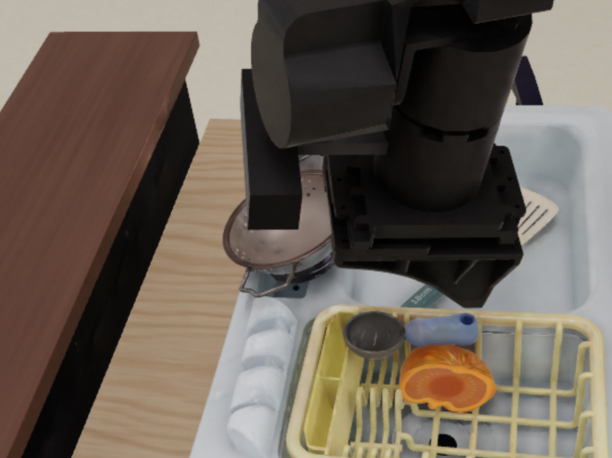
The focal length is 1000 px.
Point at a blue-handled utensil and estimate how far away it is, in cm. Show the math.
Pixel: (388, 331)
Endpoints: (342, 335), (478, 335)
Size in the image = 478 - 342 = 136 px
True size: about 8.7 cm
Distance from the camera = focal length * true size / size in the image = 1000 * 8.7 / 136 = 64.0 cm
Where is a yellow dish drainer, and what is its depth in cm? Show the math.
Pixel: (329, 414)
Endpoints: (298, 385), (607, 407)
Size in the image = sqrt((607 - 298)^2 + (407 - 385)^2) = 310 px
True size: about 18.7 cm
Distance from the camera = focal length * true size / size in the image = 1000 * 18.7 / 310 = 60.3 cm
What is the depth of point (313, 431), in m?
0.63
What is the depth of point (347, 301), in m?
0.69
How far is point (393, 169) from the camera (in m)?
0.50
